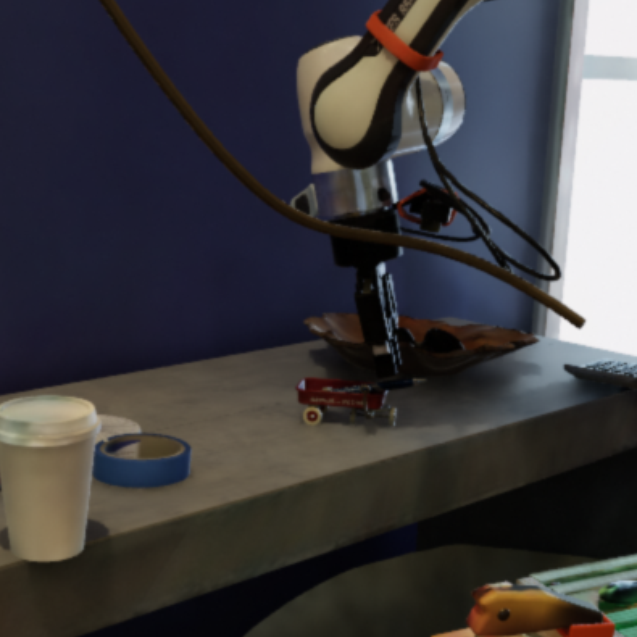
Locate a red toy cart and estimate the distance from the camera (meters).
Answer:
(316, 407), 1.422 meters

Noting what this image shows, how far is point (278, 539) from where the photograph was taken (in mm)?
1218

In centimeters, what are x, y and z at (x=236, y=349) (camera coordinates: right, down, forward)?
(-11.5, 4.3, 177.8)

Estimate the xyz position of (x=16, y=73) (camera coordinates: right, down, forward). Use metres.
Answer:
(-0.340, -0.276, 1.450)

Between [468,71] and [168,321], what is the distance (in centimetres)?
70.4

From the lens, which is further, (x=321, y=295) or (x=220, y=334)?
(x=321, y=295)

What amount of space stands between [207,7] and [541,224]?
0.873 metres

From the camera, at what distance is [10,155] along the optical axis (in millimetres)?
1460

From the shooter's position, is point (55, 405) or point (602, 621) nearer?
point (602, 621)

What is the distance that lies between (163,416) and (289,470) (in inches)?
8.91

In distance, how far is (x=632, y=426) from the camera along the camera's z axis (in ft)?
5.470

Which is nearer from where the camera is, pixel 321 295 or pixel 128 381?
pixel 128 381

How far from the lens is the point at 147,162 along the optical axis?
160.9cm

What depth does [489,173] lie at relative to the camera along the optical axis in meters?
2.150

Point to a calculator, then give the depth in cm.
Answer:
(592,371), 162.6 cm

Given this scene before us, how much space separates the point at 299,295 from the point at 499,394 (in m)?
0.385

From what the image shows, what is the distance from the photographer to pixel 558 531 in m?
1.913

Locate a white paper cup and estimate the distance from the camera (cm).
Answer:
[60, 510], 99.9 cm

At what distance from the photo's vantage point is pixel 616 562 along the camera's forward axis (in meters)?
1.023

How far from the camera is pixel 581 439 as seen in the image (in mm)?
1581
